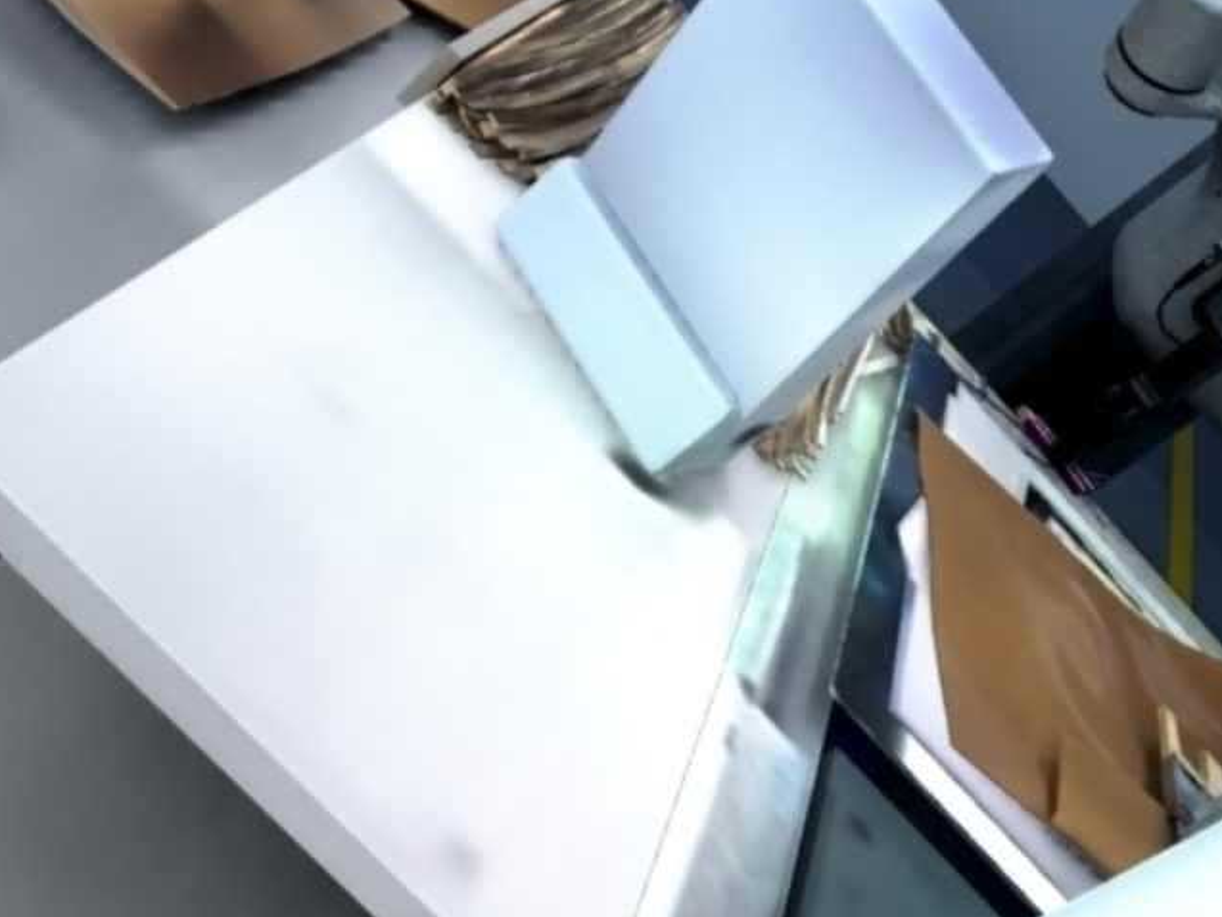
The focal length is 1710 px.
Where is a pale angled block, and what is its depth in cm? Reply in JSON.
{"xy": [741, 250], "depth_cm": 75.3}
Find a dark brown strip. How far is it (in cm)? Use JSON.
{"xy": [507, 87], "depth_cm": 89.1}
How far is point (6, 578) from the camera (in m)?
0.634
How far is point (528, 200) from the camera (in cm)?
80.8
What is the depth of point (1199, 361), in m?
1.161
